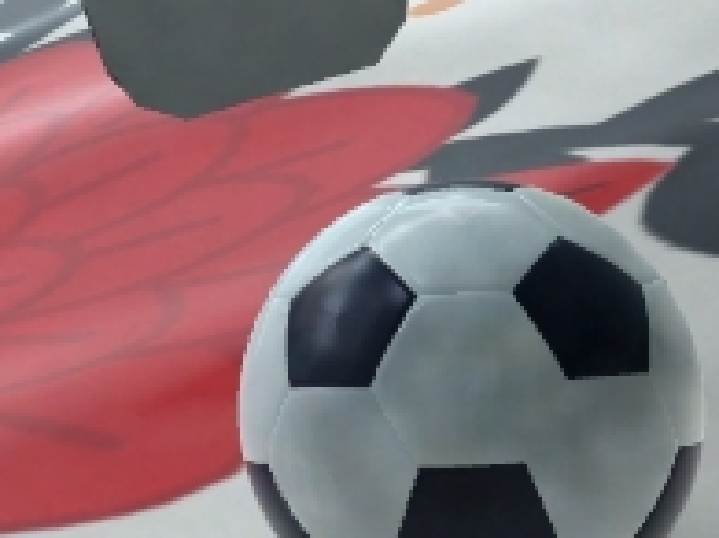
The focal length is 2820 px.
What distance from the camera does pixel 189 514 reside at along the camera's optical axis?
0.260 meters

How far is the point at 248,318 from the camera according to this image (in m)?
0.298

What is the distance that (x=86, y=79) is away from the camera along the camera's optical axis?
41.1 centimetres

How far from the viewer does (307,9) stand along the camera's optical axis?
0.156 meters

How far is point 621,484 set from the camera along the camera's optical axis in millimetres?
200

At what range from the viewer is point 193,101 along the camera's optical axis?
0.159 meters

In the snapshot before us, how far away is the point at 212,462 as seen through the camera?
0.269 metres

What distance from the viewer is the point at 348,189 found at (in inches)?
13.02

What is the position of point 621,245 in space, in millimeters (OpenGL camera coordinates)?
(19, 2, -207)

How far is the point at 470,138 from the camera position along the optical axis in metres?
0.334
